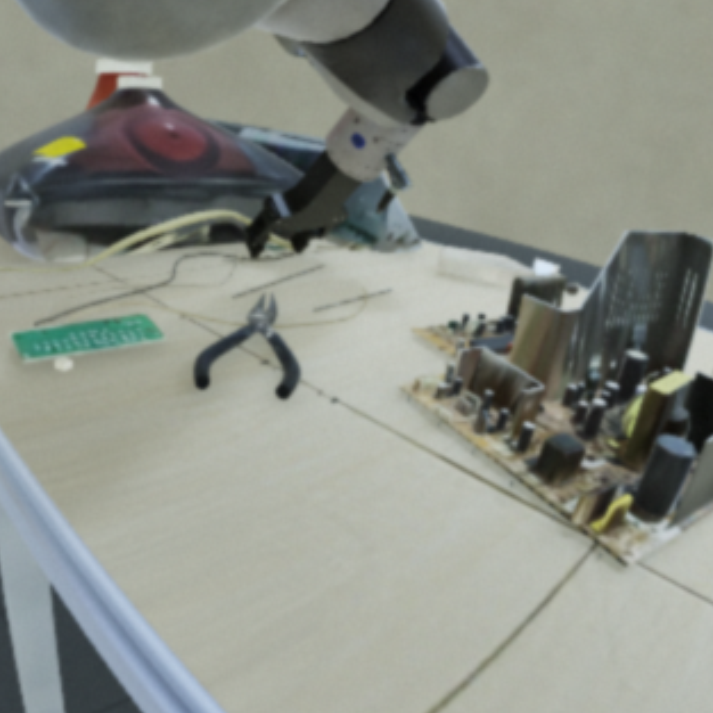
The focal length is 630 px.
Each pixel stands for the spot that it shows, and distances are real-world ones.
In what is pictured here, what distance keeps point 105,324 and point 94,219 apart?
0.608ft

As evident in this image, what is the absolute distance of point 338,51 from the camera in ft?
0.958

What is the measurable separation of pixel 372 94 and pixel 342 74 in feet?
0.124

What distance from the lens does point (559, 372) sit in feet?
1.217

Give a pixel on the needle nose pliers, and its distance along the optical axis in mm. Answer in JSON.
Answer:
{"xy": [281, 351], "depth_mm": 384}

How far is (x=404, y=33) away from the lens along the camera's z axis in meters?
0.301

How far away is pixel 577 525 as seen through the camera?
0.860ft

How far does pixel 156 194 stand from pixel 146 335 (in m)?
0.223

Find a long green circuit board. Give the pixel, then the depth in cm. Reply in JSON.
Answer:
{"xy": [67, 345], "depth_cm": 34.5}

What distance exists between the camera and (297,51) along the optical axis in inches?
20.68

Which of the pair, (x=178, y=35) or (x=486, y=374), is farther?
(x=486, y=374)

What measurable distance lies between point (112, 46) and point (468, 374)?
0.273 m

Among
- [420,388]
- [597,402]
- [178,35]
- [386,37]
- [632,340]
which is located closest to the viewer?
[178,35]

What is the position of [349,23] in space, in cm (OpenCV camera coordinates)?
(0.4, -14.6, 25.6)

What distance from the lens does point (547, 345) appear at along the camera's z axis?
1.196 feet

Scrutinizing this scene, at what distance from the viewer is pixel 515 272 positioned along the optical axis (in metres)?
0.619

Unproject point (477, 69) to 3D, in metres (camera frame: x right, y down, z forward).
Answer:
(0.096, -0.196, 0.414)

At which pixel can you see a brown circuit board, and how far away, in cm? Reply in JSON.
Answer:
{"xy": [629, 456], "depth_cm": 31.6}

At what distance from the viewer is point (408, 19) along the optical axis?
0.293 m
